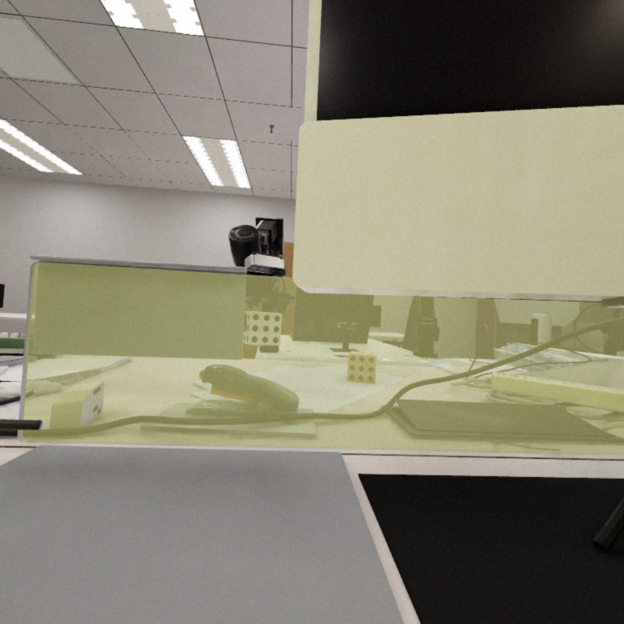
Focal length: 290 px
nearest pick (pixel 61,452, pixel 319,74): Pixel 319,74
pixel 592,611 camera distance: 132 millimetres
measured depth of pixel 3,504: 171 millimetres
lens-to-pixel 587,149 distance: 113 millimetres
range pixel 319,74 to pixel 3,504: 291 millimetres
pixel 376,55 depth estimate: 136 millimetres
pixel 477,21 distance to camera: 131 millimetres
